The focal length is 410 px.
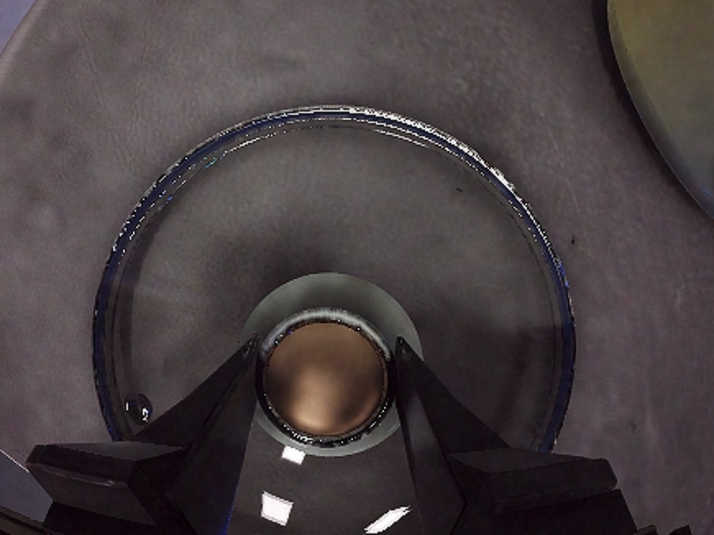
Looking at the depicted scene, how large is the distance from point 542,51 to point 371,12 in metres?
0.112

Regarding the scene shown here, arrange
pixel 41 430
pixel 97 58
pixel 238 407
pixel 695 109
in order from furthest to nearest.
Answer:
pixel 97 58
pixel 41 430
pixel 695 109
pixel 238 407

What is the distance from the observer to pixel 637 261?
0.208 metres

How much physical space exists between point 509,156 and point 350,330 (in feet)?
0.481

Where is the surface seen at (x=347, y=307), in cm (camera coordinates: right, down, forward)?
(-0.4, 1.5, 15.0)

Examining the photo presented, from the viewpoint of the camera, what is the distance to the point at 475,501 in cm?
6.7

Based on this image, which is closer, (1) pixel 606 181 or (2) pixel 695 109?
(2) pixel 695 109

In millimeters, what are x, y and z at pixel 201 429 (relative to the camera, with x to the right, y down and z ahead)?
(-37, 39, 89)

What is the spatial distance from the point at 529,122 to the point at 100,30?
0.293 metres

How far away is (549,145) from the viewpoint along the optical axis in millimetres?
213

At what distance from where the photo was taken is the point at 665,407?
0.199 metres

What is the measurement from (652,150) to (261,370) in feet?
0.880

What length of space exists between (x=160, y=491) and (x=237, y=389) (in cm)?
4.2

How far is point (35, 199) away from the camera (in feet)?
0.662

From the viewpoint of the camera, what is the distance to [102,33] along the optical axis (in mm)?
215

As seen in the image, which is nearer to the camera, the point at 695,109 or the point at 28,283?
the point at 695,109

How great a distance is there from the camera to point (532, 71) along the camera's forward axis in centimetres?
21.9

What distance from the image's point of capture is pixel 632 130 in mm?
217

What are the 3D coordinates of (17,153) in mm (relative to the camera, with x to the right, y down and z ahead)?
(-232, -77, 205)

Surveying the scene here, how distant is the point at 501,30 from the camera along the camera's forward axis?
22.1 centimetres

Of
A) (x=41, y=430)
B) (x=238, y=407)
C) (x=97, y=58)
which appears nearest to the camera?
(x=238, y=407)

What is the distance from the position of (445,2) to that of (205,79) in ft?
0.521
